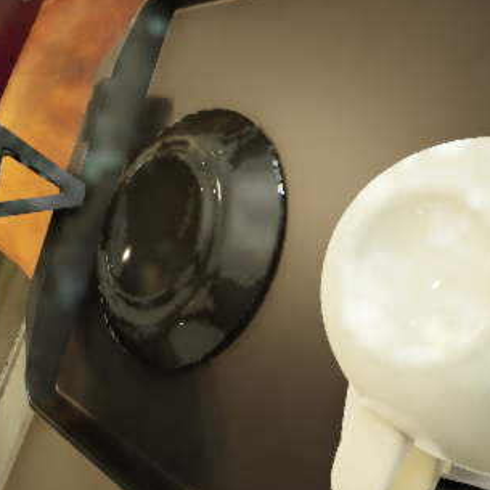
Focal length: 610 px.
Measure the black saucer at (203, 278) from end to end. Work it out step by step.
Actual span ≈ 14.9 cm
Endpoints: (130, 356), (249, 118)
Apparent span = sqrt((249 - 130)^2 + (356 - 118)^2) = 266 px
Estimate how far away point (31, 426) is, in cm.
115.6
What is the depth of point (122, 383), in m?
0.360
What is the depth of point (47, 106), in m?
0.656
